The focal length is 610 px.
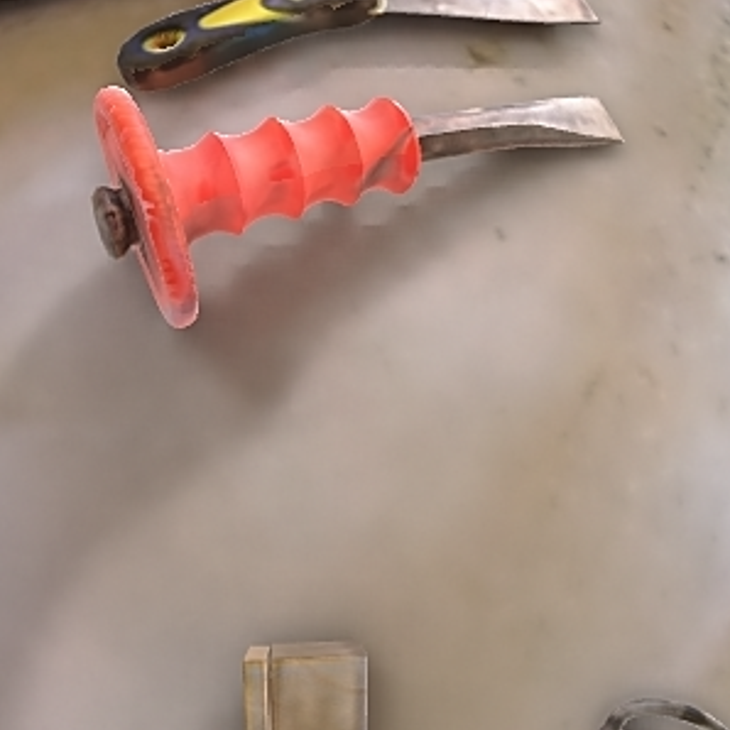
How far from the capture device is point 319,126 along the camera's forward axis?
182mm

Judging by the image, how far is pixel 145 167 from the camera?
13.6 centimetres

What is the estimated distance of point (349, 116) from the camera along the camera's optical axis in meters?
0.184

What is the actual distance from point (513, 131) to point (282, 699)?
0.210m

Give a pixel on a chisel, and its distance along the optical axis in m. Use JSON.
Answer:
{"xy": [351, 165], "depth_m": 0.183}

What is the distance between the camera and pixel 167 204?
0.139m

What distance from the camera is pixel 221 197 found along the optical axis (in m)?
0.170

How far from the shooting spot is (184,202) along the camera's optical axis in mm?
164

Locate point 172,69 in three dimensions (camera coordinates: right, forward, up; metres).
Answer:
(-0.069, 0.214, 0.119)

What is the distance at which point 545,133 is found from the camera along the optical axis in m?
0.220

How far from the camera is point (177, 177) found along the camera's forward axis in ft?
0.533

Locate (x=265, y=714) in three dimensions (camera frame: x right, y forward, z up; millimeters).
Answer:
(-29, 158, -102)
